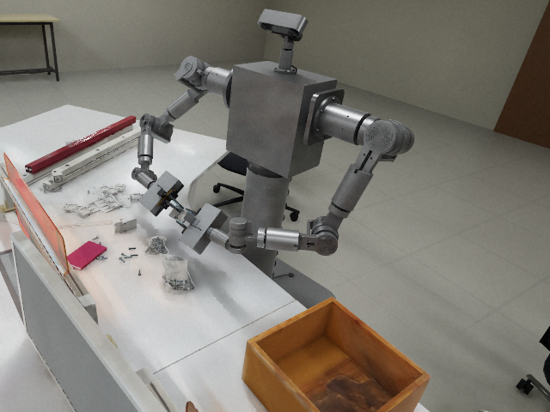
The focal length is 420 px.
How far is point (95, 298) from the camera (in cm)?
126.8
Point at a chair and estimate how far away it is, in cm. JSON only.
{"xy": [527, 385], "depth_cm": 194.5}
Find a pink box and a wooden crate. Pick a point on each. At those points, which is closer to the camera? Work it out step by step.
Pink box: at (92, 249), depth ≈ 145.5 cm
Wooden crate: at (326, 350), depth ≈ 114.4 cm
Compare the depths: 114.4 < 145.5
Answer: wooden crate
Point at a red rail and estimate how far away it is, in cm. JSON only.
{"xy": [122, 124], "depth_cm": 239.6}
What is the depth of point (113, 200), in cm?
174.9
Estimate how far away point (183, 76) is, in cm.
152.0
